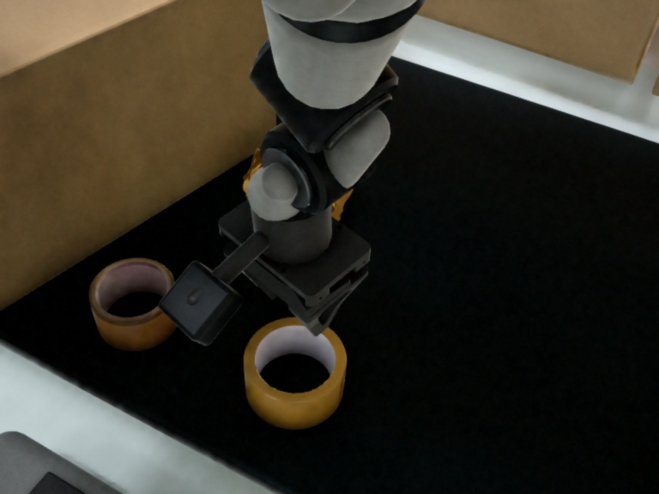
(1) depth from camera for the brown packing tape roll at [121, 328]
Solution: 0.696m
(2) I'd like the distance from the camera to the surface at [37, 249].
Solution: 0.740m
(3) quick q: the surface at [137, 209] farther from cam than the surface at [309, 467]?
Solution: Yes
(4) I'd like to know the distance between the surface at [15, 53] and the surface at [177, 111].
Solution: 0.192m
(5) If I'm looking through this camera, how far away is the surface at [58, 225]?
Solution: 0.744m
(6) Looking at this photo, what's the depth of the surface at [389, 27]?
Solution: 0.240m
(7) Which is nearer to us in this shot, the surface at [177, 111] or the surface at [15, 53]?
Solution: The surface at [15, 53]
